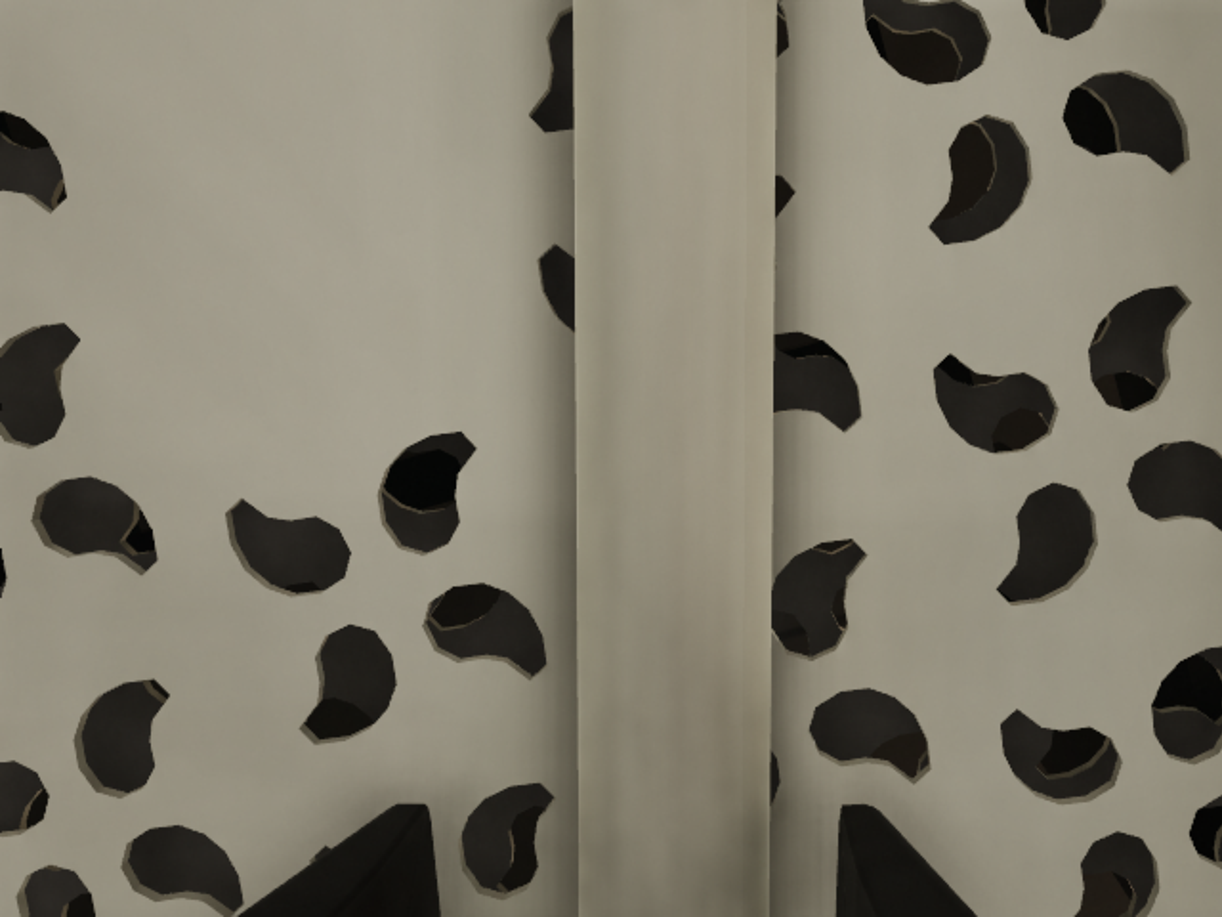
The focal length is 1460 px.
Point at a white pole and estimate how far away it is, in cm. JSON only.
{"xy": [682, 807], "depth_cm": 11.9}
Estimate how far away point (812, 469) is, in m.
0.132
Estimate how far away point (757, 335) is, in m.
0.118
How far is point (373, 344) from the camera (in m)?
0.131
